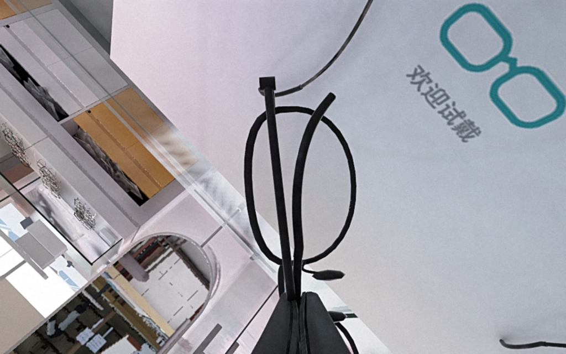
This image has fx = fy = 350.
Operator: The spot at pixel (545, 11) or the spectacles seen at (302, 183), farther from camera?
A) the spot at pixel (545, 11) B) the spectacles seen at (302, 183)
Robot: A
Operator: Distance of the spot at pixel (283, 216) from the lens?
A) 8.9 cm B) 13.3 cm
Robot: A
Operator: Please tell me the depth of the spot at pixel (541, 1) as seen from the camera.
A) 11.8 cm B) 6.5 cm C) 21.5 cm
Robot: A
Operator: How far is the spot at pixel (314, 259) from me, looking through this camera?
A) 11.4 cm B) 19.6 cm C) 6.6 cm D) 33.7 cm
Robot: A
